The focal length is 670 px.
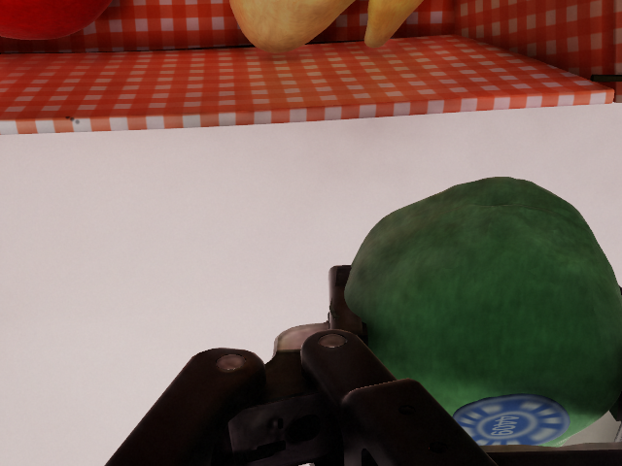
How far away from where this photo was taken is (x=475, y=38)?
283 mm

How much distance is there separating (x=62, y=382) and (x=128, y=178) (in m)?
0.102

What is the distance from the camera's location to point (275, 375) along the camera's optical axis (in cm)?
12.4

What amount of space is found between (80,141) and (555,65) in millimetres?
197

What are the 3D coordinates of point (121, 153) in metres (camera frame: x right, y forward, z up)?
(-0.084, 0.297, 0.035)

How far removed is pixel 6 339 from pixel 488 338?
0.832 ft

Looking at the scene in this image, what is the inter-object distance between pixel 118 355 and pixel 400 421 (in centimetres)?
24.9

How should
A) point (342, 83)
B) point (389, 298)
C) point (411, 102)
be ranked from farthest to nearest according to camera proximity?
point (342, 83) → point (411, 102) → point (389, 298)

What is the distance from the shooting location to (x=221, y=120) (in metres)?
0.202

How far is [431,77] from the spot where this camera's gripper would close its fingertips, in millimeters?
92

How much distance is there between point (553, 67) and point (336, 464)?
17.4 centimetres

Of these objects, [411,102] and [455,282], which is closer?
[455,282]

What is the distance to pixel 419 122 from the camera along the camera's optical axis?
0.313 m

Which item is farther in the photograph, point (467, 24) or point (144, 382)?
point (144, 382)

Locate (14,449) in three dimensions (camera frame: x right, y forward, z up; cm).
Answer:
(-14.1, 31.9, -10.3)

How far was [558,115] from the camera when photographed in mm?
322

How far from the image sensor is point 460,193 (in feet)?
0.485

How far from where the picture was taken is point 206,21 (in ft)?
0.928

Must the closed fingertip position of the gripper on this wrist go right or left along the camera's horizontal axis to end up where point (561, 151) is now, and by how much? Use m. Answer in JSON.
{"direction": "right", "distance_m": 0.084}

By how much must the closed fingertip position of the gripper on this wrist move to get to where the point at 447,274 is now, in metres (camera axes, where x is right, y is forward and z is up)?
(-0.011, -0.043, 0.008)

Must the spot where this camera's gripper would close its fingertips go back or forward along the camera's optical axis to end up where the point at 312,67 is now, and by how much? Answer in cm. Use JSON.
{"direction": "forward", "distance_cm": 7.8}

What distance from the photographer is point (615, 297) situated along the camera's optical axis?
5.06 inches

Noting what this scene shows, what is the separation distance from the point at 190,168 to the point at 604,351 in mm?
215

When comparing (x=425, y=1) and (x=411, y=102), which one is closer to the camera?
(x=411, y=102)

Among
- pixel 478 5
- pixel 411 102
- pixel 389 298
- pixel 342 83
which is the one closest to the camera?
pixel 389 298

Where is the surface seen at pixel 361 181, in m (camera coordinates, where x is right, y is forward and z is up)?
(0.023, 0.315, 0.024)

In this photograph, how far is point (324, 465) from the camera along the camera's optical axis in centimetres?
12.5
